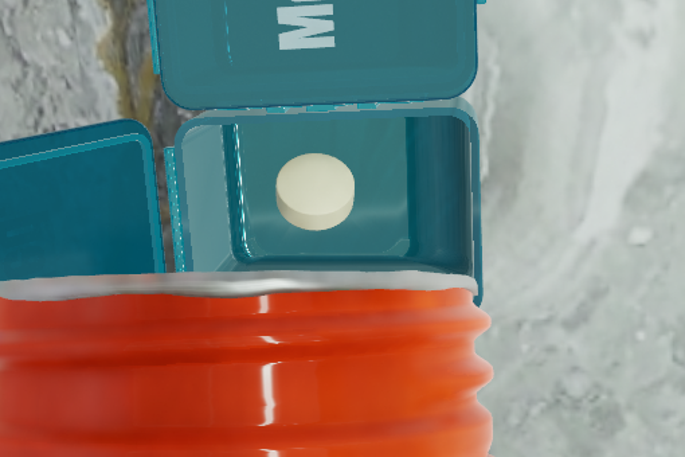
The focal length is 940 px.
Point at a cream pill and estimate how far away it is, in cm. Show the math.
Location: (300, 191)
Edge pixels: (277, 191), (354, 191)
Apparent size = 354 - 277 = 77 px
Actual size ≈ 1.1 cm
Distance = focal length × actual size / apparent size = 940 × 1.1 / 77 = 13.4 cm
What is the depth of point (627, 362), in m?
0.136
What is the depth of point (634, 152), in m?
0.130
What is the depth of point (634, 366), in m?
0.136
